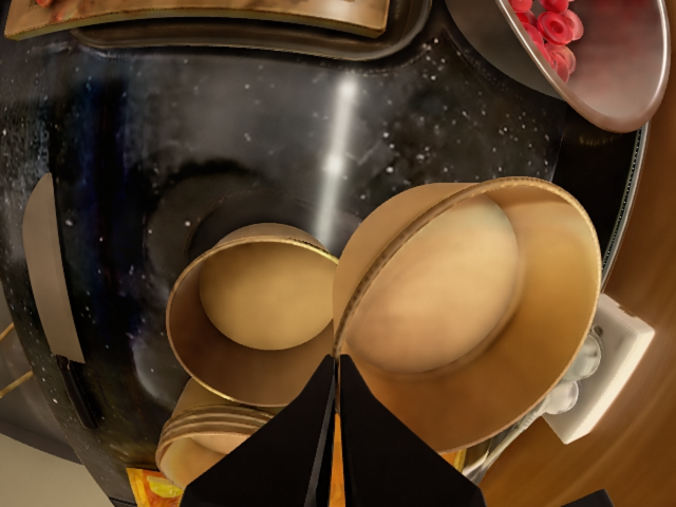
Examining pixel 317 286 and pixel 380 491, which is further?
pixel 317 286

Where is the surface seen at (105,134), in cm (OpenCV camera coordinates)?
(-17.6, -9.0, 18.6)

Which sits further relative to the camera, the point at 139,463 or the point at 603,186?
the point at 139,463

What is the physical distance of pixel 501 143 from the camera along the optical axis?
24.4cm

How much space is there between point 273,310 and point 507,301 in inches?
7.20

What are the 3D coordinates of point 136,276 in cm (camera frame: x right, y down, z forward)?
(-17.0, 1.9, 23.3)

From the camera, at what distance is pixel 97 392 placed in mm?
271

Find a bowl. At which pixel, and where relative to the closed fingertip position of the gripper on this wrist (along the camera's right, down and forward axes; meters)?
(265, 419), offset (-0.057, 0.090, 0.113)

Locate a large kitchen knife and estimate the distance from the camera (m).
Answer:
(43,205), 0.189 m

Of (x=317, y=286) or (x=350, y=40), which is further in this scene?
(x=317, y=286)

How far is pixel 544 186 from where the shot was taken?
0.317 ft

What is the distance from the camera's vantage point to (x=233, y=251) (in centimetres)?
23.8

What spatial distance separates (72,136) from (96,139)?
26 millimetres

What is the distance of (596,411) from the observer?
17.1cm

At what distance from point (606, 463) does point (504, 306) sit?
0.20m

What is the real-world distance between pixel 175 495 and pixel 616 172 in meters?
0.62

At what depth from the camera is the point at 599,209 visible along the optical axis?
0.21 m

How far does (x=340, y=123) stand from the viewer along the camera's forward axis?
0.22 meters

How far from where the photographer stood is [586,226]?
10.9cm
